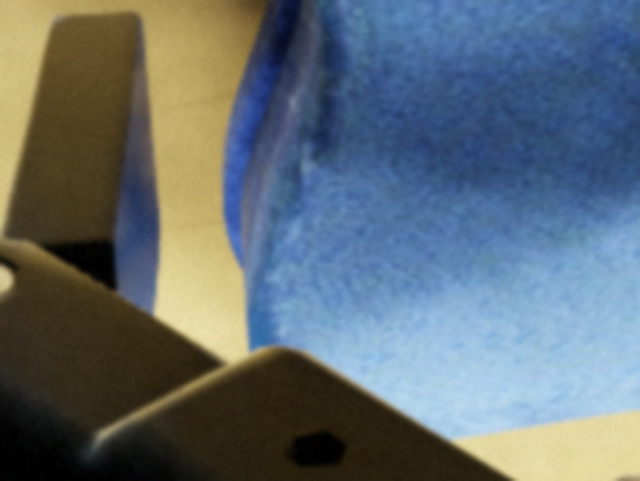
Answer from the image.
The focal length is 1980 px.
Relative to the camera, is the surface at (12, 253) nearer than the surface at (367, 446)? no
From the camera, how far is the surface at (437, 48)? 16.7 centimetres
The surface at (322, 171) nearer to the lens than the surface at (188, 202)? yes
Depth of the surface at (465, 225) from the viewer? 18.9 centimetres
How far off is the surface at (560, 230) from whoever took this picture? 19.2 centimetres
